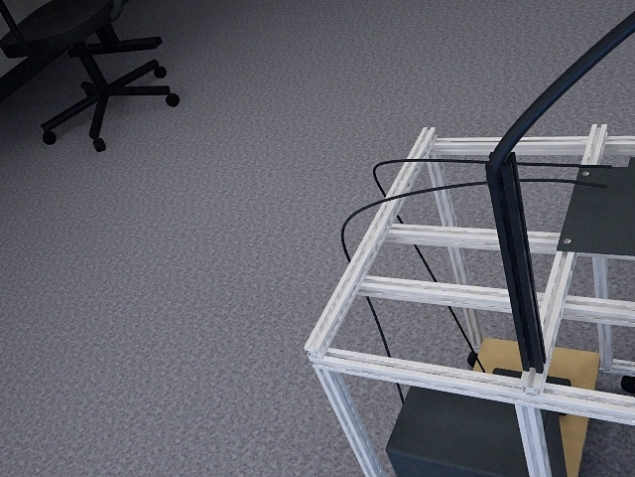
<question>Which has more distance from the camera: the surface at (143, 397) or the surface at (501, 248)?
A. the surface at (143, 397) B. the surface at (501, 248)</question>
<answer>A. the surface at (143, 397)</answer>
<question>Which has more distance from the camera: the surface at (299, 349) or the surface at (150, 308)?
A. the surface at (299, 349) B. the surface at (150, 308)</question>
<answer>B. the surface at (150, 308)</answer>
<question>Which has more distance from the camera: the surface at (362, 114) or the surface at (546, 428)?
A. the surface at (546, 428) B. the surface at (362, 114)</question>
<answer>B. the surface at (362, 114)</answer>
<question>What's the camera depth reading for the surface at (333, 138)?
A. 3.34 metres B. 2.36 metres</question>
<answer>B. 2.36 metres</answer>
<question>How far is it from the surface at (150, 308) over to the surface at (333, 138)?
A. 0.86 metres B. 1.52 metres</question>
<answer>A. 0.86 metres</answer>
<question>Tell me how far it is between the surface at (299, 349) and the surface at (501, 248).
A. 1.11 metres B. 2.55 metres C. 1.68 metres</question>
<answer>A. 1.11 metres</answer>
